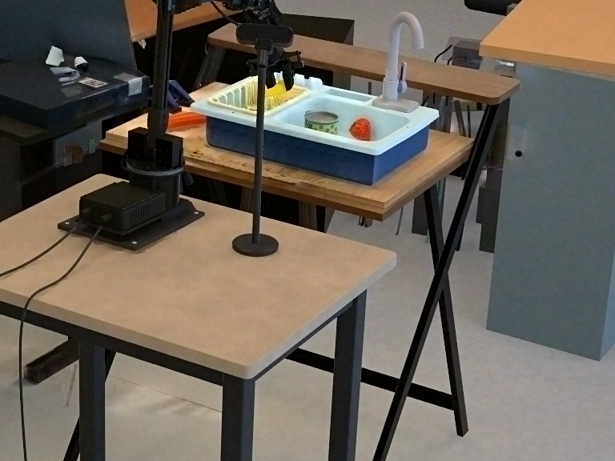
[INFO] the faucet spout located at x=393, y=86 camera distance (m): 2.89
[INFO] the red strawberry located at x=362, y=134 depth (from camera) (m): 2.87
[INFO] pixel x=316, y=240 camera distance (m): 2.58
